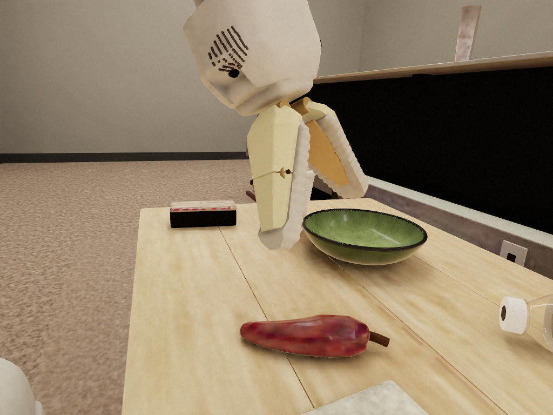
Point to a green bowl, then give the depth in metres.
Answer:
(357,240), 0.665 metres

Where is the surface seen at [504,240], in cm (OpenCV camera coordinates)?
(55.9, 8.0, 88.6)

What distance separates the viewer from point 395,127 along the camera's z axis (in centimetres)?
141.7

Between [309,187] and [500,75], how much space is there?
726 mm

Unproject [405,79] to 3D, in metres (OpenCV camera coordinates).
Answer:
(0.483, -0.479, 1.346)

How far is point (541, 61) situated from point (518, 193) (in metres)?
0.339

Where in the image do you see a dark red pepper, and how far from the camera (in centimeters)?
(345, 330), 35.5 centimeters

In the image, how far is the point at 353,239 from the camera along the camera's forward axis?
672 mm

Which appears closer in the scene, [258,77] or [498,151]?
[258,77]

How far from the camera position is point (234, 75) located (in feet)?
0.808

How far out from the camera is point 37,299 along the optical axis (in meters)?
1.271

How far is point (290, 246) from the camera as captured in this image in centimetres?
23.6

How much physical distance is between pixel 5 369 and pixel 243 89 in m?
0.634

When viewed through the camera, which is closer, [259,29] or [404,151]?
[259,29]

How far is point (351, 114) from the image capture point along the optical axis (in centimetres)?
168.4

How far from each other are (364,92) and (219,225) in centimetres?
112.6

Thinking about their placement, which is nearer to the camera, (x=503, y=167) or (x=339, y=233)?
(x=339, y=233)

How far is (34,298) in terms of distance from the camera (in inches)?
50.16

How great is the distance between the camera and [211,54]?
239 millimetres
